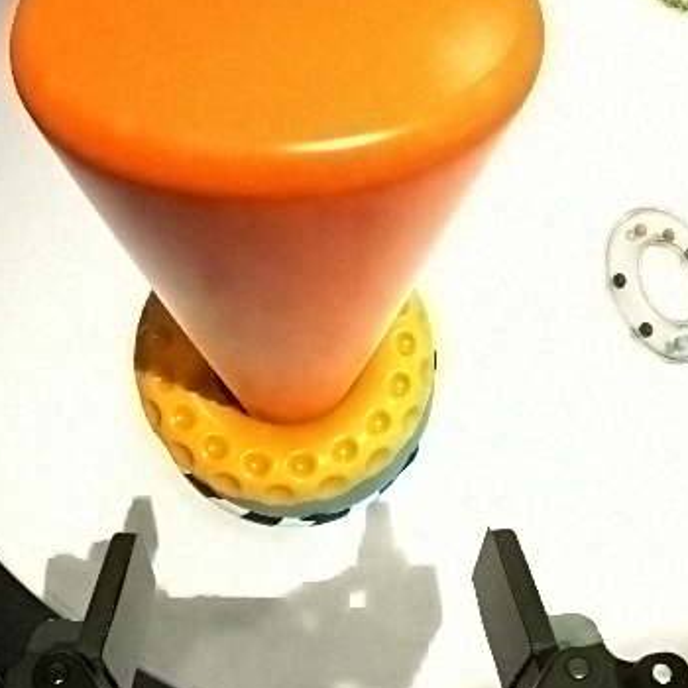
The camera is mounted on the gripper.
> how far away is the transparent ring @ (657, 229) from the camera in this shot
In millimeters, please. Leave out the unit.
230
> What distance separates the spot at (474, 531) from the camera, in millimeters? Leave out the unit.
207
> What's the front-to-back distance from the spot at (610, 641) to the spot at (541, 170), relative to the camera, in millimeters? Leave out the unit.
58
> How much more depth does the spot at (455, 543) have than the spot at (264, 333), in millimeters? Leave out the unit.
152
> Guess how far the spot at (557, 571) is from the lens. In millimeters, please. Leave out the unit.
205
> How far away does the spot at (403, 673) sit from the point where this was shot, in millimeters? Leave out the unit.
188
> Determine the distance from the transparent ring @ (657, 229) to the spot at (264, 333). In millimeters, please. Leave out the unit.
251
